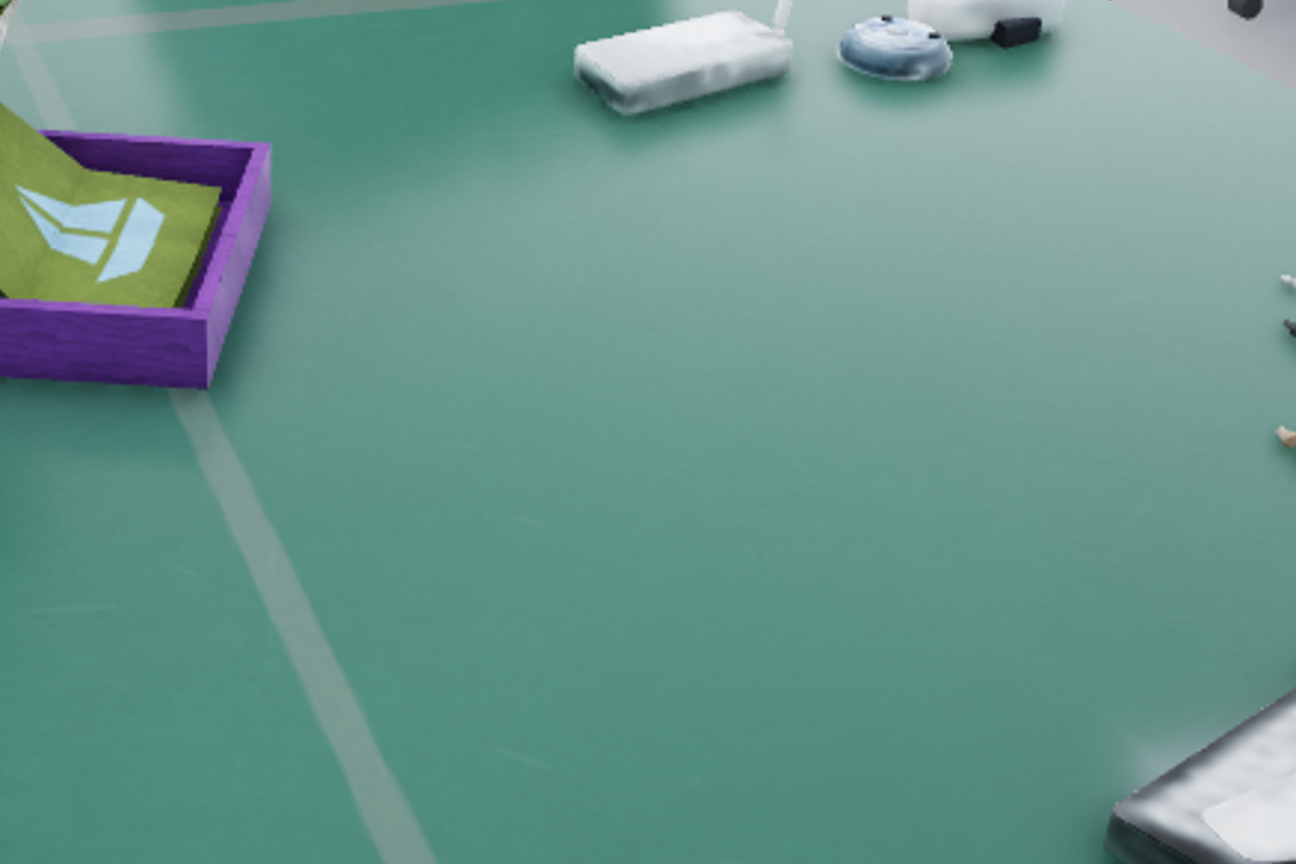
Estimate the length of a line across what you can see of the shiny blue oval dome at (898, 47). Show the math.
Actual size ≈ 7.4 cm
Edge pixels: (838, 47), (946, 47)
Size in pixels = 946 − 838 = 108 px
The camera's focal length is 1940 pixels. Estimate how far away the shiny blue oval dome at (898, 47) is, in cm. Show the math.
Depth = focal length × actual size ÷ size in pixels = 1940 × 7.4 ÷ 108 = 132.9 cm
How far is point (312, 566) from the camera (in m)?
0.809
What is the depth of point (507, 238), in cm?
109.0
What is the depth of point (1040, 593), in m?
0.816
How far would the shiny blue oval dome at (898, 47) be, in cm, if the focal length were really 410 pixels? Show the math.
Depth = focal length × actual size ÷ size in pixels = 410 × 7.4 ÷ 108 = 28.1 cm
